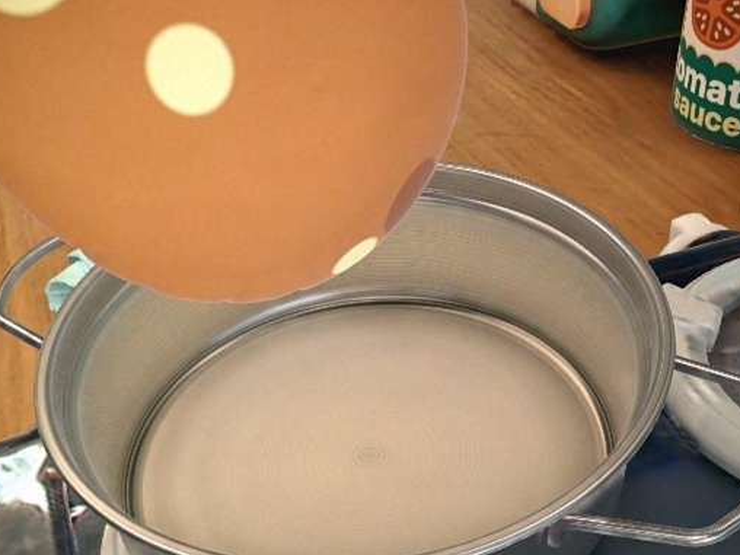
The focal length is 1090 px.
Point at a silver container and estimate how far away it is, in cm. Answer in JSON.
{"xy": [493, 452], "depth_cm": 19.2}
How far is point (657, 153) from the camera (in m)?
0.389
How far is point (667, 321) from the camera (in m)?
0.168
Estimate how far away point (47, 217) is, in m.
0.099
